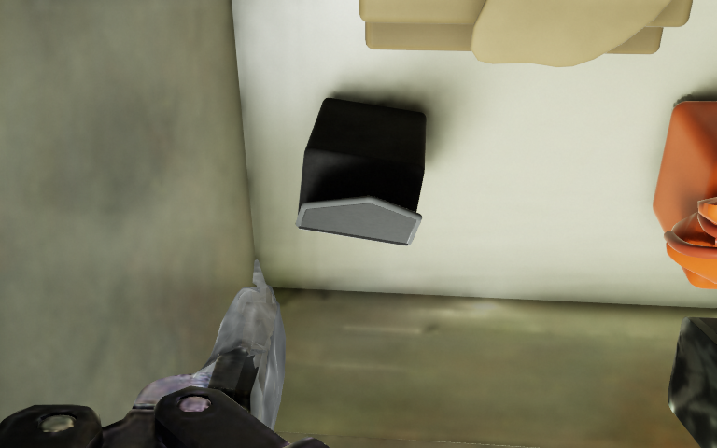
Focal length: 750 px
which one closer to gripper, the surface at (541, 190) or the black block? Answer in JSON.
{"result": "black block"}
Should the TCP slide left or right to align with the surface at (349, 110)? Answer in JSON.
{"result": "left"}
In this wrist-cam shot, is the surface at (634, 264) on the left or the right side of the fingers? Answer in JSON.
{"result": "right"}
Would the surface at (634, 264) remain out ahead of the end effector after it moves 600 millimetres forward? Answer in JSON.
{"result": false}
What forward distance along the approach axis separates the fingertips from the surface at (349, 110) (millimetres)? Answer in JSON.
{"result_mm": 261}
